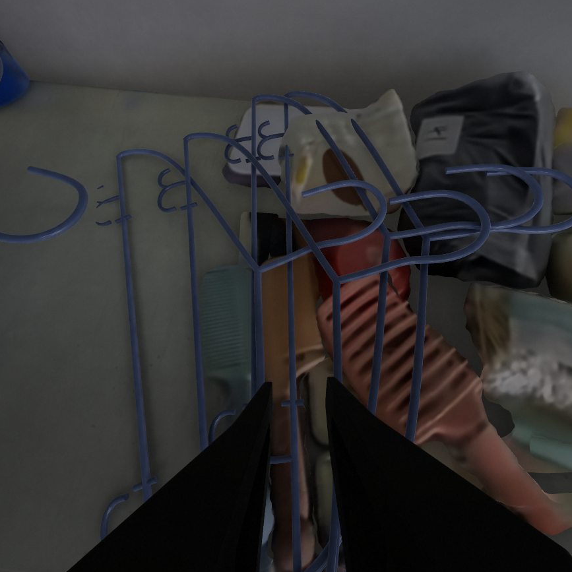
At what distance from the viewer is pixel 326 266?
0.204m

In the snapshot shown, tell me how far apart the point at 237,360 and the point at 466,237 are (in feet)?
0.691

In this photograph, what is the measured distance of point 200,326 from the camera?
22.5 centimetres

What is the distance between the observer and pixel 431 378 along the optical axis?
18.2 centimetres

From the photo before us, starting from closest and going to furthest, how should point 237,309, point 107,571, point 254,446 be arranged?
1. point 107,571
2. point 254,446
3. point 237,309

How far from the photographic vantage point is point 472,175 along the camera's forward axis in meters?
0.239

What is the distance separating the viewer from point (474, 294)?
0.213 metres

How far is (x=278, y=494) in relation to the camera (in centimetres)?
16.4

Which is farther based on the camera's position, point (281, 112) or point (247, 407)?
point (281, 112)

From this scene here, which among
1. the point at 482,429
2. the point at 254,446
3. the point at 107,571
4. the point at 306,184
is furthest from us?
the point at 306,184

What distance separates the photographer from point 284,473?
0.558 ft

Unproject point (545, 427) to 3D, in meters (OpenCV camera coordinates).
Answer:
(0.178, 0.097, 0.173)

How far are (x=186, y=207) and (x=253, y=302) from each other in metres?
0.119

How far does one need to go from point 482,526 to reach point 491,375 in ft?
0.619

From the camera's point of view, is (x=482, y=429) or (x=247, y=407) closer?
(x=247, y=407)

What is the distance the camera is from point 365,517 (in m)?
0.074

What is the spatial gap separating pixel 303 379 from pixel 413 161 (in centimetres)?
22.8

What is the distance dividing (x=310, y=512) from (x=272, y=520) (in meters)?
0.023

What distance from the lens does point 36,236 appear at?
19.3 cm

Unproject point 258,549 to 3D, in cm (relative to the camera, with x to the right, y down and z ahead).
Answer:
(-0.7, 7.2, 7.4)

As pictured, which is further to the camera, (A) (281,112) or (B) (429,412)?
(A) (281,112)

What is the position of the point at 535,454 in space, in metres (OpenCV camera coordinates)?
(0.160, 0.108, 0.163)

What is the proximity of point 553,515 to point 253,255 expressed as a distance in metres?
0.255
